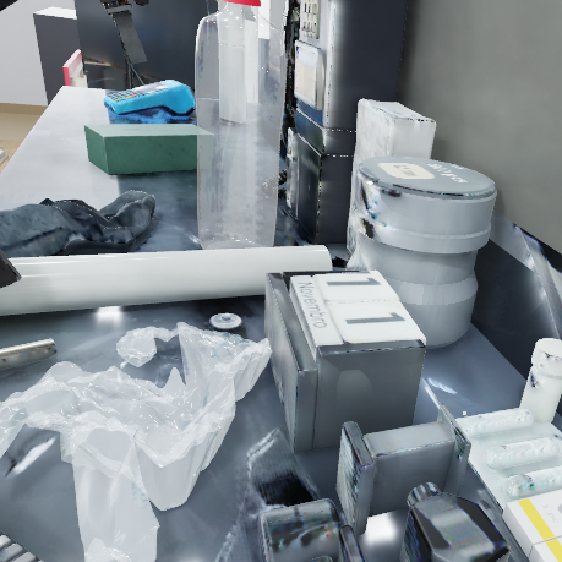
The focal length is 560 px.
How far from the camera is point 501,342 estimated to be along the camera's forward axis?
45.6 cm

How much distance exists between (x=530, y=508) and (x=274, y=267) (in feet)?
1.026

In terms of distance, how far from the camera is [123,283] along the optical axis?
1.619 feet

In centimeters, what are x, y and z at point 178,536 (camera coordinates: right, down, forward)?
(-4.9, 13.3, 29.2)

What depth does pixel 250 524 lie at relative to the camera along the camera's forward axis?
0.974 ft

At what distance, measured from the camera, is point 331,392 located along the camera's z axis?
330mm

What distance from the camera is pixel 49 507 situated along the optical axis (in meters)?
0.314

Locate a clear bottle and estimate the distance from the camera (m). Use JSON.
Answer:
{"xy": [224, 140], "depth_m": 0.557}

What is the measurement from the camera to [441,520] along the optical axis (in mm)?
243

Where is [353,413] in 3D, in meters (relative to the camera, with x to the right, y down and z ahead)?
(0.047, 0.084, 0.340)

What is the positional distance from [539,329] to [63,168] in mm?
708

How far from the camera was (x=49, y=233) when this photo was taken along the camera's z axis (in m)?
0.593

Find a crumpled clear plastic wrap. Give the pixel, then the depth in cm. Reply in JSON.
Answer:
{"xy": [129, 462], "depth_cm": 26.6}

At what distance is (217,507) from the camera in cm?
30.9
